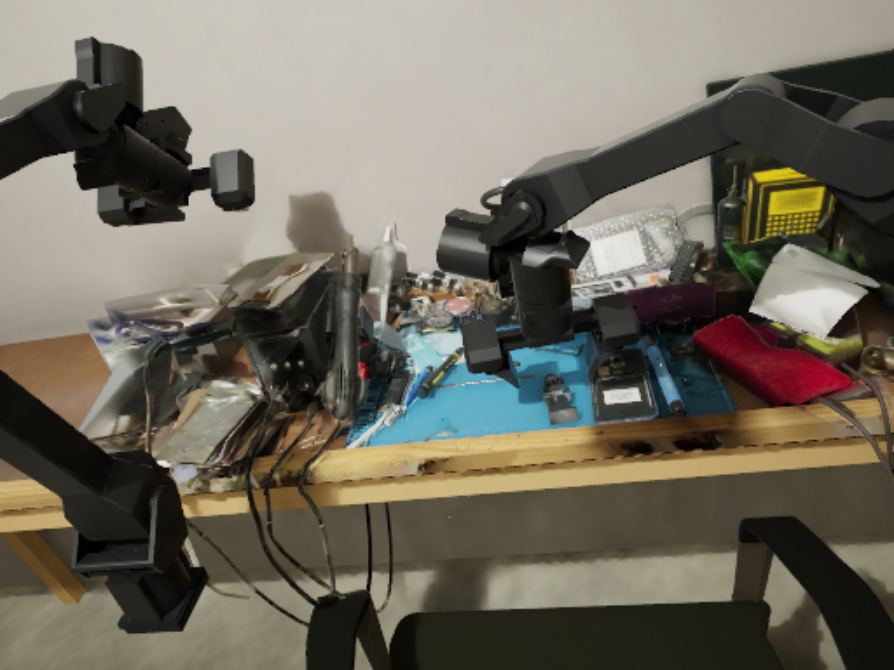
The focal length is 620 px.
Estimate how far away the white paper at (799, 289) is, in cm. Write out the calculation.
True size ≈ 10.1 cm
Edge pixels: (765, 274), (846, 310)
Apparent size = sqrt((846 - 765)^2 + (310 - 274)^2) = 89 px
Distance from the camera = focal length * true size / apparent size = 620 * 10.1 / 89 = 70.4 cm
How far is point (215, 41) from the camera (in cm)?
88.1
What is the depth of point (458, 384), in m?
0.850
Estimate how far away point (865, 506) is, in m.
1.312
